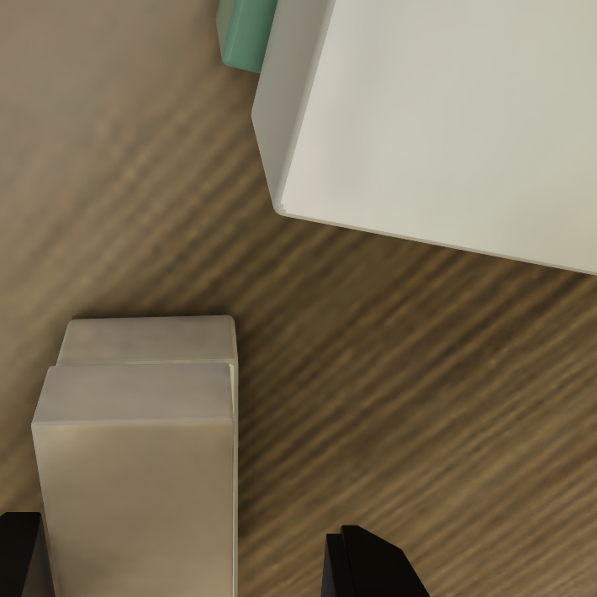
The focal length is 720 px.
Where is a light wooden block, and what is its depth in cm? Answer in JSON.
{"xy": [144, 508], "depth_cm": 11.1}
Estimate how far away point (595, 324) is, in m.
0.133
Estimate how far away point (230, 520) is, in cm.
11.3
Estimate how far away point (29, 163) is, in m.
0.115
